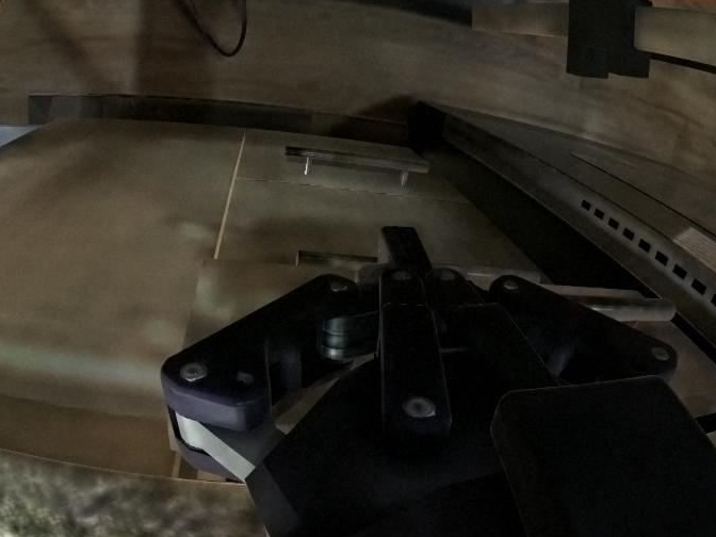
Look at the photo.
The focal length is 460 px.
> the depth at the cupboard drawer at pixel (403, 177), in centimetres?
about 59.6 centimetres
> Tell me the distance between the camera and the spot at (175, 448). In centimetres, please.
about 14.5 centimetres
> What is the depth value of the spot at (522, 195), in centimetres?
about 49.3 centimetres
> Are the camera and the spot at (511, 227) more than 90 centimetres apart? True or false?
false
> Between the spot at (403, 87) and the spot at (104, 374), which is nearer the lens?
the spot at (104, 374)
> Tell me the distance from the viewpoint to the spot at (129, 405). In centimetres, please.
about 19.4 centimetres
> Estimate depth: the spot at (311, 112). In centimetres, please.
about 84.4 centimetres
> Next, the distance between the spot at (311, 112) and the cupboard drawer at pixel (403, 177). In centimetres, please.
about 33.8 centimetres
